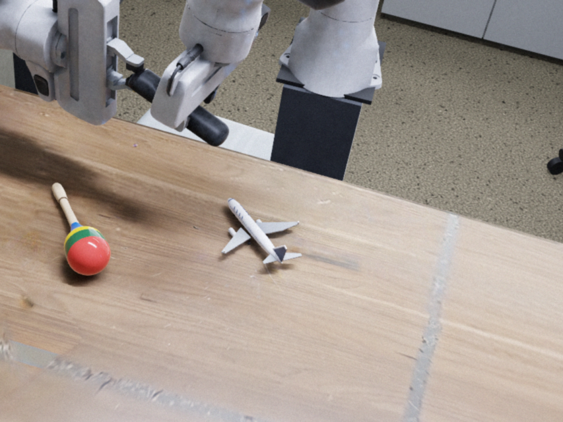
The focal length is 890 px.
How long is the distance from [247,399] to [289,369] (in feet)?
0.235

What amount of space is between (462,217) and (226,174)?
1.193 feet

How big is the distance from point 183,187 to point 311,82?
35.1 centimetres

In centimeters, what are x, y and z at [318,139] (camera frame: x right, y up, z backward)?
(6.6, 12.9, -160.8)

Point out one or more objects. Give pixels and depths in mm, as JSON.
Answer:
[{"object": "white toy airplane", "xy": [276, 254], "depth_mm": 1212}, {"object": "colourful toy maraca", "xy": [91, 248], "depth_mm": 1131}]

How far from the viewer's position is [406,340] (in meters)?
1.165

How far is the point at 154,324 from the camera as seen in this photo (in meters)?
1.123

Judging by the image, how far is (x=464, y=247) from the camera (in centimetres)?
131.2

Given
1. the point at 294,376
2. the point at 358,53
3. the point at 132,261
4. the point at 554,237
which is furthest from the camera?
the point at 554,237

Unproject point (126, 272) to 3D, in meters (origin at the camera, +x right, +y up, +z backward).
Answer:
(-0.205, -0.082, -1.180)

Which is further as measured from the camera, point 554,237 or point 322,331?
point 554,237

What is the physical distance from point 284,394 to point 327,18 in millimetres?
671

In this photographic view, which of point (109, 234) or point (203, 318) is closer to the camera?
point (203, 318)

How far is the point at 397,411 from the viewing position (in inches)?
42.50

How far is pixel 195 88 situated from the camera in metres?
1.049

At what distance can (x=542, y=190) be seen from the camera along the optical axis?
2837 mm

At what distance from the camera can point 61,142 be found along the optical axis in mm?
1354

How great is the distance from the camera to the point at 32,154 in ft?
4.347
